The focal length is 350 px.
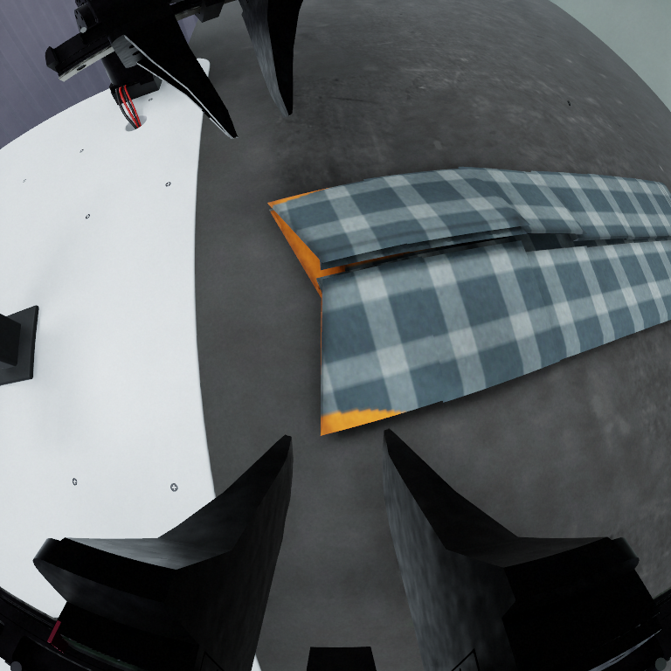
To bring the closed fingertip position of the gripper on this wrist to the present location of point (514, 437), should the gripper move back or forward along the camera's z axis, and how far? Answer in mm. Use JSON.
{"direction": "forward", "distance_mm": 64}

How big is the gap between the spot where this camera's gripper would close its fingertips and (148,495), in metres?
0.135

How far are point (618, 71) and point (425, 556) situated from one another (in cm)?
75.7

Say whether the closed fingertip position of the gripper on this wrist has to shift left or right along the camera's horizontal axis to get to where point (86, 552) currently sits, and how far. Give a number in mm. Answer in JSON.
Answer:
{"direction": "left", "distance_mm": 40}

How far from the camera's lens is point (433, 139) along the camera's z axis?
0.246 metres

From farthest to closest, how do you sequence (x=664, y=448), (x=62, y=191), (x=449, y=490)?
(x=62, y=191)
(x=664, y=448)
(x=449, y=490)

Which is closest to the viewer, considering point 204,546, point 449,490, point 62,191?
point 204,546

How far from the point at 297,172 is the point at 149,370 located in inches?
6.72

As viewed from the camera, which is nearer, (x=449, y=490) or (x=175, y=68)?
(x=449, y=490)

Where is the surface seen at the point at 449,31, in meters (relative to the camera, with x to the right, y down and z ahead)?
(0.154, -0.410, 0.321)

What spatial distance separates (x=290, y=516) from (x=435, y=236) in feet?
0.553

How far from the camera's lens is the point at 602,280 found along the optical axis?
0.198m

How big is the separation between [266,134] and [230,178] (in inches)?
2.13

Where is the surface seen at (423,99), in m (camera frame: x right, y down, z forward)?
(0.082, -0.220, 0.264)

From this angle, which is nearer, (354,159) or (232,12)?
(354,159)

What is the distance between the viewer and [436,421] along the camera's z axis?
0.599 feet

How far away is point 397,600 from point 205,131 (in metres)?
0.374

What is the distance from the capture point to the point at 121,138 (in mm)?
258

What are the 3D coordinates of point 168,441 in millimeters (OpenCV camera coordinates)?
(-97, 62, 179)

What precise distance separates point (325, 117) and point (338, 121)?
0.041 feet

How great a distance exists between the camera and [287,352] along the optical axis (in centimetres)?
19.5

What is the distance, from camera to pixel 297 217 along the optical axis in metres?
0.194

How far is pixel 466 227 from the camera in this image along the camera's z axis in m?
0.175

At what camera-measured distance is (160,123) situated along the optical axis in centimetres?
26.0

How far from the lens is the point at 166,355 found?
0.194 m

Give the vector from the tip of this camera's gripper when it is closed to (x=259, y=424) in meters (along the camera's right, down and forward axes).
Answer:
(-0.042, 0.009, 0.069)

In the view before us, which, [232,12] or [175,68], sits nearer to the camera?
[175,68]
